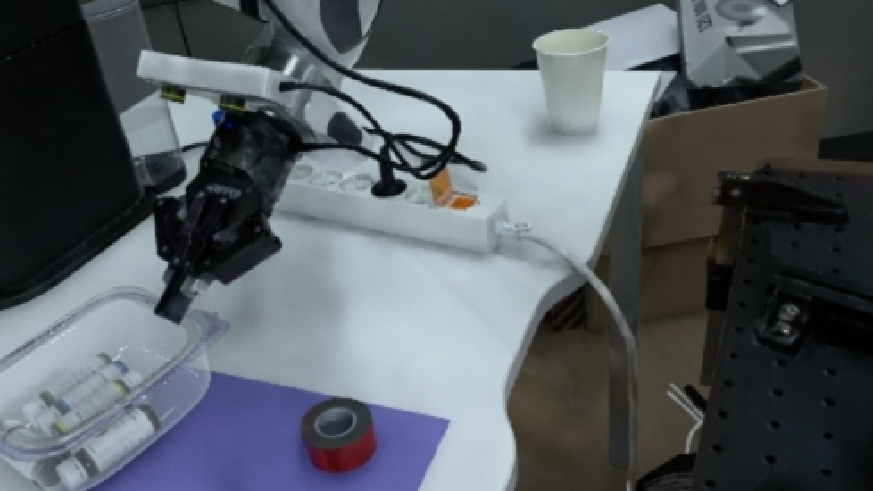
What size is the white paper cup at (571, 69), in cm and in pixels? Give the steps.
Real span ≈ 13.1 cm
Edge pixels: (571, 29), (571, 135)
Apparent span = 135 − 29 = 106 px
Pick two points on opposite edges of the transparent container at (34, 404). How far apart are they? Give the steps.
Real span ≈ 18.1 cm
Edge pixels: (1, 456), (198, 308)
Apparent span = √((198 − 1)² + (456 − 308)²) = 246 px
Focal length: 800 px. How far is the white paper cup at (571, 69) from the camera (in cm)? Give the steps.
Depth = focal length × real span ÷ apparent span = 800 × 13.1 ÷ 106 = 98.9 cm
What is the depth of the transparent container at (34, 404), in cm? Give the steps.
Depth = focal length × real span ÷ apparent span = 800 × 18.1 ÷ 246 = 58.9 cm
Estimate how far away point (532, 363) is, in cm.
173.8
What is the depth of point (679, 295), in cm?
176.7
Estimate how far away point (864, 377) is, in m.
0.528
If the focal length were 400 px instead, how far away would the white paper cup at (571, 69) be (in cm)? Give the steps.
Depth = focal length × real span ÷ apparent span = 400 × 13.1 ÷ 106 = 49.4 cm
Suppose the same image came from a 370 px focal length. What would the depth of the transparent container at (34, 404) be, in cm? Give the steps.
Depth = focal length × real span ÷ apparent span = 370 × 18.1 ÷ 246 = 27.2 cm
